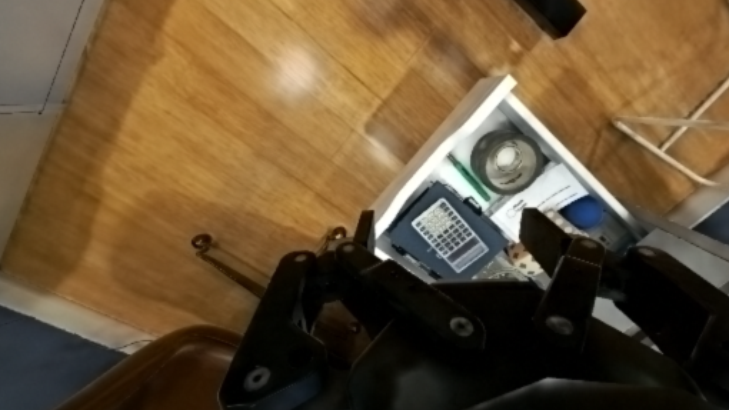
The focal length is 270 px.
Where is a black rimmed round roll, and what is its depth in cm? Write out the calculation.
Location: (531, 165)
Edges: (482, 135), (531, 184)
Size in pixels = √((531 − 482)² + (184 − 135)²) = 69 px
Physical size ≈ 10.8 cm
Distance = focal length × physical size ÷ size in pixels = 270 × 10.8 ÷ 69 = 42.3 cm
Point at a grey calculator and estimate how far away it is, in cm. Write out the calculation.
Location: (458, 247)
Edges: (434, 248), (465, 221)
Size in pixels = √((465 − 434)² + (248 − 221)²) = 41 px
Physical size ≈ 6.9 cm
Distance = focal length × physical size ÷ size in pixels = 270 × 6.9 ÷ 41 = 45.4 cm
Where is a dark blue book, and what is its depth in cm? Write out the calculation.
Location: (412, 243)
Edges: (423, 263), (471, 209)
Size in pixels = √((471 − 423)² + (263 − 209)²) = 72 px
Physical size ≈ 12.9 cm
Distance = focal length × physical size ÷ size in pixels = 270 × 12.9 ÷ 72 = 48.4 cm
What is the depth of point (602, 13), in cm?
83.1
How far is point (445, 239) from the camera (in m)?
0.45
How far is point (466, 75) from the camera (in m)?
0.87
